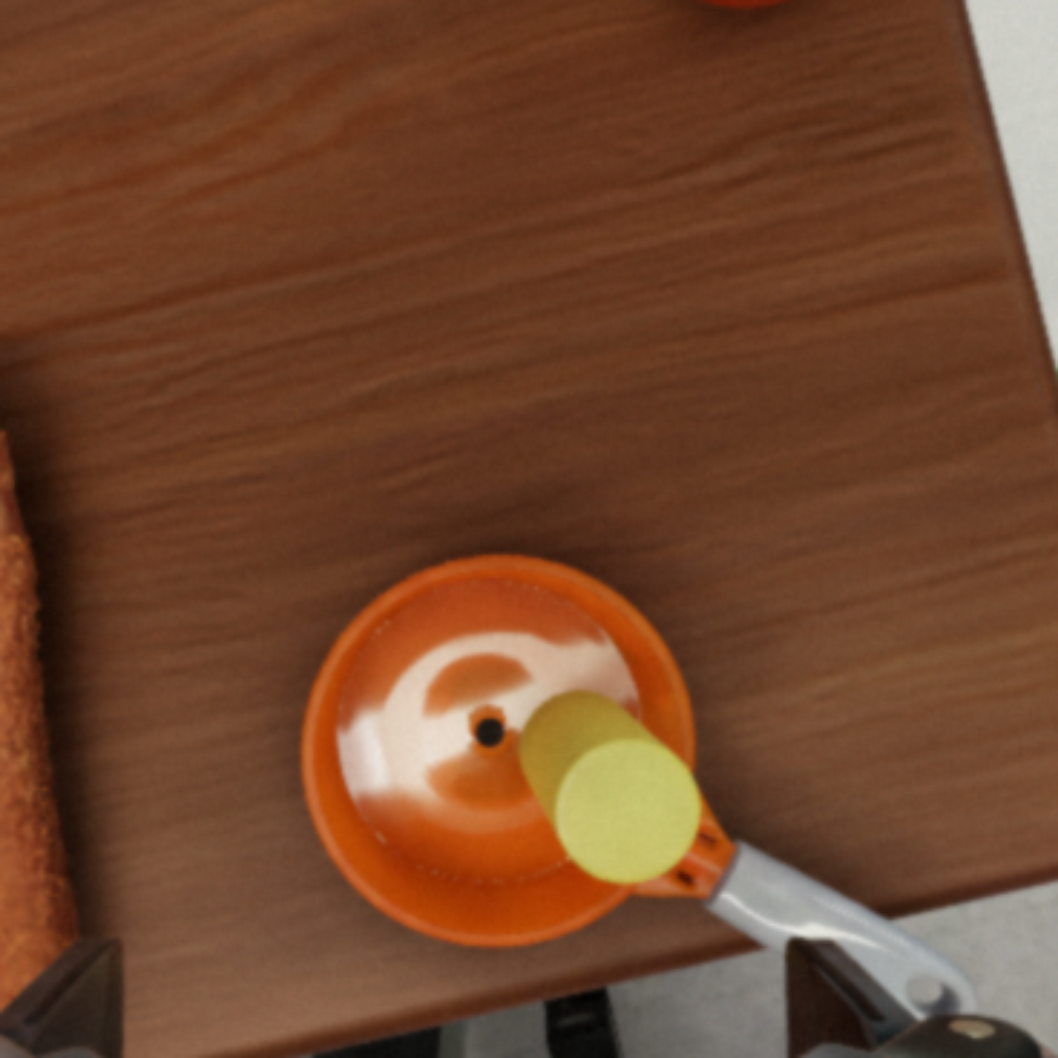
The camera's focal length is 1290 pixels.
**How far should the jaws open to grab the yellow block?
a. 1.5 cm b. 2.9 cm c. 0.8 cm**
b. 2.9 cm

**Depth estimate for the yellow block, please.
a. 54.0 cm b. 25.9 cm**
b. 25.9 cm

